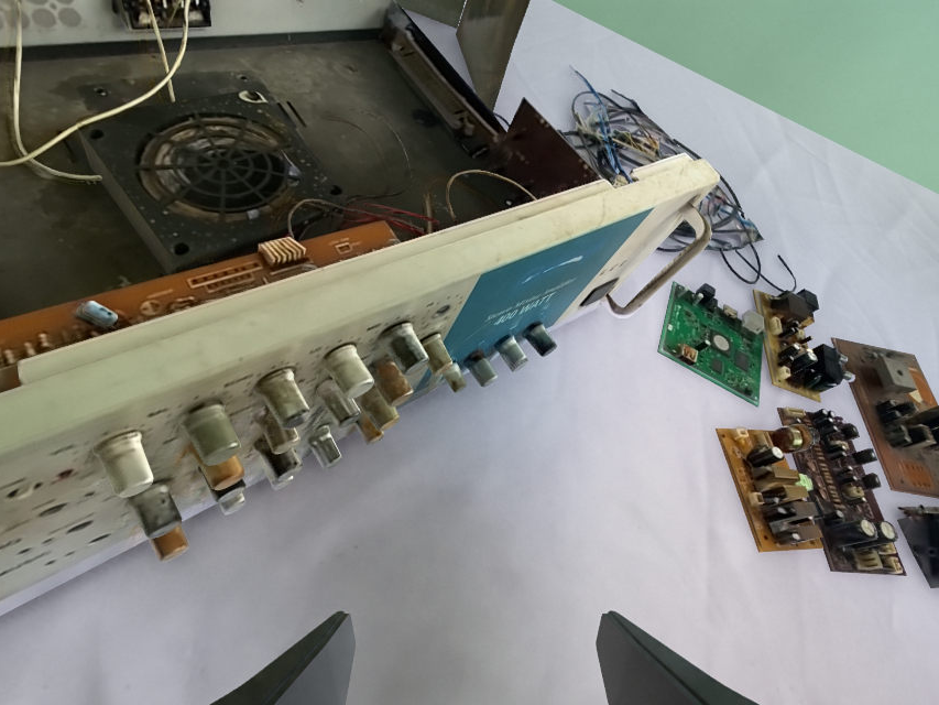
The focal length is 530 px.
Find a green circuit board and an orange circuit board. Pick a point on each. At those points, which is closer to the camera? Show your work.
Green circuit board: pixel (710, 338), depth ≈ 47.5 cm
Orange circuit board: pixel (774, 509), depth ≈ 38.7 cm
Comparison: 38.7 < 47.5
Answer: orange circuit board
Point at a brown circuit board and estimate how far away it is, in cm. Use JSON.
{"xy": [914, 466], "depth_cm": 47.9}
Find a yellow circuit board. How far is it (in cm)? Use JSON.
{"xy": [784, 372], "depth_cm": 47.0}
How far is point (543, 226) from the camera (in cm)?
25.4
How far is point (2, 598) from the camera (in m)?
0.217
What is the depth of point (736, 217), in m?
0.575
